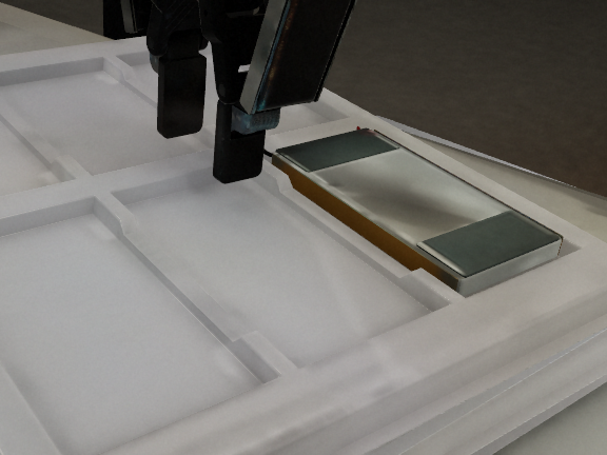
Q1. How far is the flat battery at (391, 216) from me, looking through this camera?
A1. 34.7 cm

Q2. How far is the spot at pixel (366, 387) from me, looking through this camera?
A2. 25.8 cm

Q3. How far is the spot at pixel (481, 301) from me, looking through this camera?
A3. 30.4 cm

